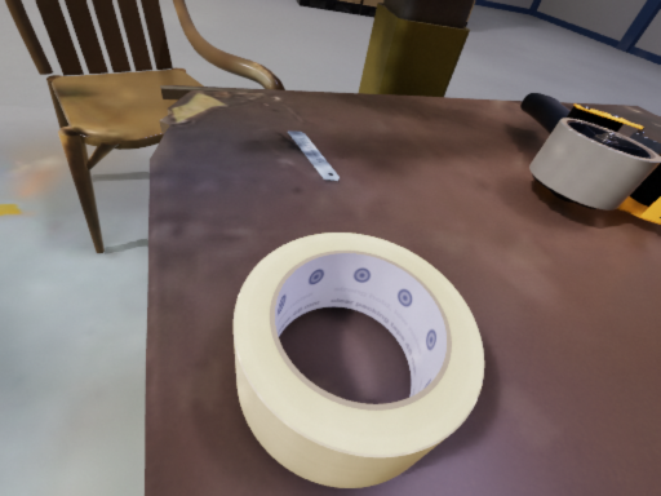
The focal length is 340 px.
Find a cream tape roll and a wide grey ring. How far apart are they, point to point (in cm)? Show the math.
Cream tape roll: at (341, 437), depth ≈ 11.1 cm
Wide grey ring: at (599, 189), depth ≈ 29.0 cm
Difference in the image plane ≈ 25.5 cm
Depth difference = 29.0 - 11.1 = 17.9 cm
Distance = sqrt(difference in the image plane^2 + depth difference^2) = sqrt(25.5^2 + 17.9^2) = 31.2 cm
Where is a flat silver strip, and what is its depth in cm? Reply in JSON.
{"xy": [298, 138], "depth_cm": 35.0}
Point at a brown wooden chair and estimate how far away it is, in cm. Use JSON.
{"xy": [100, 122], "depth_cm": 92.2}
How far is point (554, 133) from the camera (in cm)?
31.3
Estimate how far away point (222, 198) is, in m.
0.265
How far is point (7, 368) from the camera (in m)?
0.822
